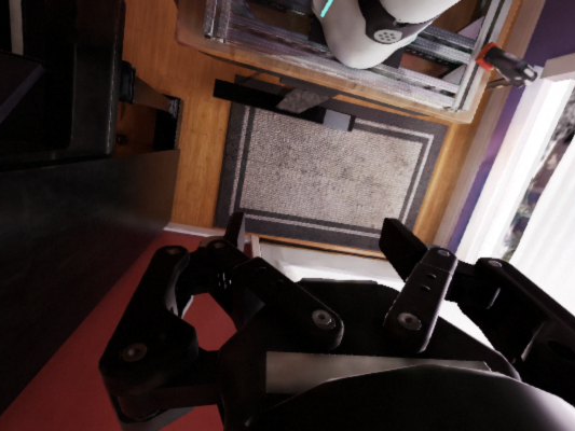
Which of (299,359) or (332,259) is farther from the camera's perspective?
(332,259)

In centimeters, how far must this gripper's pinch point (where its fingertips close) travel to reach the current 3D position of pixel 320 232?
128.5

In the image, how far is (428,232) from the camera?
1571mm

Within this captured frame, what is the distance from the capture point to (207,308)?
2.455 ft

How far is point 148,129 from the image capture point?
1.159 metres

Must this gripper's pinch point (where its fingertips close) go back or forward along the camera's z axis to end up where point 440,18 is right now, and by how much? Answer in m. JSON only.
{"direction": "forward", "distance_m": 0.330}

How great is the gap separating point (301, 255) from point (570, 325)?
1246 millimetres

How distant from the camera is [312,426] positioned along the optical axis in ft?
0.124

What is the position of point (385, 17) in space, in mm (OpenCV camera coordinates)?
(117, -239, 322)

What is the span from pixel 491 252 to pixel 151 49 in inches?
71.83

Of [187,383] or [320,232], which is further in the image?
[320,232]

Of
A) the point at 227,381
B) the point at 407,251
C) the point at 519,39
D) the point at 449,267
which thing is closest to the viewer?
the point at 227,381

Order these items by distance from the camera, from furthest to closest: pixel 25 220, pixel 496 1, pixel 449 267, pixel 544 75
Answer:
pixel 544 75 → pixel 496 1 → pixel 25 220 → pixel 449 267

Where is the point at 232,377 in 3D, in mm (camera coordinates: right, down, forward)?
(-14, 40, 63)

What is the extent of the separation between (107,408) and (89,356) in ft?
0.445

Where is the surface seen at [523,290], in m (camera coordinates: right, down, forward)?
(0.085, 0.027, 0.101)

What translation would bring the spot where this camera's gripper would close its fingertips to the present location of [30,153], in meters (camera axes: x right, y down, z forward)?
(-0.387, -0.092, 0.170)

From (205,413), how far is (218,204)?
0.961 m

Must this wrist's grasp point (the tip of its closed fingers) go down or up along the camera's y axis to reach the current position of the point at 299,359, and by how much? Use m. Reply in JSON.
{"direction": "down", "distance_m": 0.034}

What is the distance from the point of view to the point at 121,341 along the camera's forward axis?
2.57 inches

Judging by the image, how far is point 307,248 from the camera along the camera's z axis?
1.430m

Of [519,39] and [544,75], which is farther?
[519,39]

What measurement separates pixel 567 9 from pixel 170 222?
1.940 m

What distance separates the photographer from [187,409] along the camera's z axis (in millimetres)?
74

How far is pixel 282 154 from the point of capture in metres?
1.292

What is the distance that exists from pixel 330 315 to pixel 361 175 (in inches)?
54.82

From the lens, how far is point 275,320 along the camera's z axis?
3.14 inches
